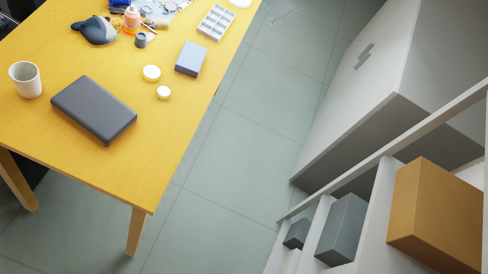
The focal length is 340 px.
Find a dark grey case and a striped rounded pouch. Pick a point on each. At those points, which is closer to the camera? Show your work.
Dark grey case: at (77, 107), depth ≈ 92.9 cm
Striped rounded pouch: at (89, 28), depth ≈ 107.1 cm
Comparison: 92.9 < 107.1
Closer: dark grey case
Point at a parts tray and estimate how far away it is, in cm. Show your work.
Pixel: (225, 16)
Edge pixels: (205, 15), (226, 29)
Apparent size = √((226 - 205)² + (29 - 15)²) = 25 px
True size ≈ 9.3 cm
Depth = focal length · true size / apparent size = 340 · 9.3 / 25 = 126.5 cm
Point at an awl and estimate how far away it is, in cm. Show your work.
Pixel: (162, 22)
Edge pixels: (146, 23), (168, 23)
Apparent size = 168 - 146 = 22 px
True size ≈ 7.9 cm
Depth = focal length · true size / apparent size = 340 · 7.9 / 22 = 122.1 cm
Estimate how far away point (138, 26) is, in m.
1.140
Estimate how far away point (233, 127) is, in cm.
220.9
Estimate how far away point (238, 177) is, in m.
2.049
